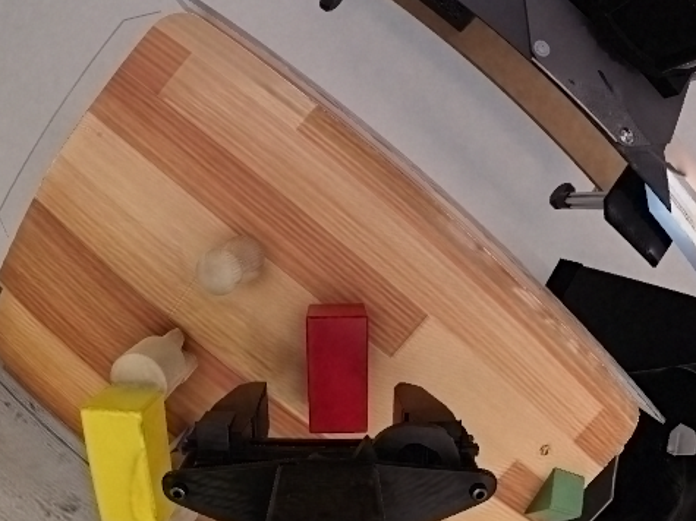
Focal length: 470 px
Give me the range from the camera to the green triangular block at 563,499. The camera is 0.245 m from the green triangular block at 563,499.
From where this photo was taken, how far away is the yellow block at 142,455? 0.160 m, roughly.
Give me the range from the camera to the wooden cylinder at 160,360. Its depth is about 0.190 m.
